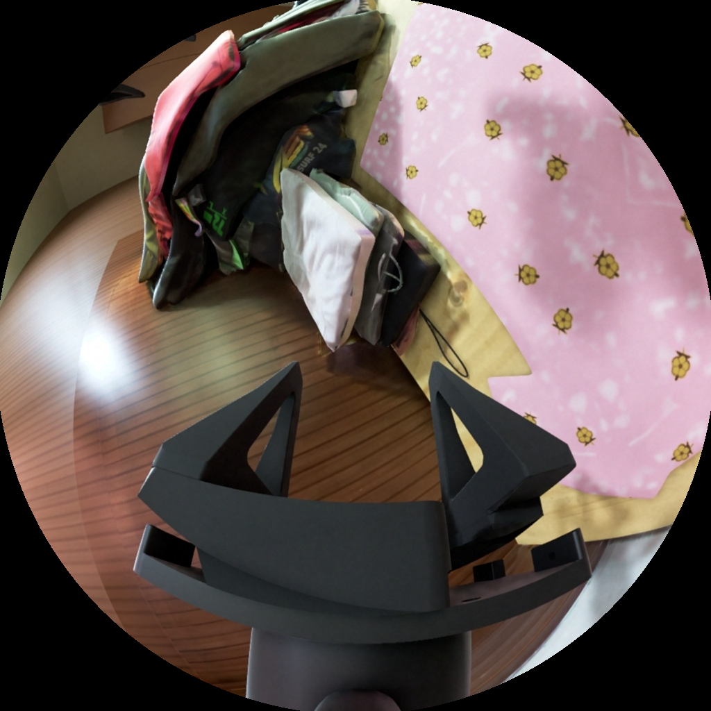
Tell me the distance from the viewpoint to the surface at 350,132. Round it. I'd estimate 0.32 meters.
Estimate how far from the lens the surface at 604,432 is. Round it. I'd say 0.14 meters.
The surface at 307,316 or the surface at 548,196: which one is farther away from the camera? The surface at 307,316 is farther.
Give the depth of the surface at 514,166 relative to the camera. Round it. I'd estimate 0.15 meters.
Would you say the surface at 514,558 lies more than 0.1 meters from where the camera is? Answer yes or no. yes
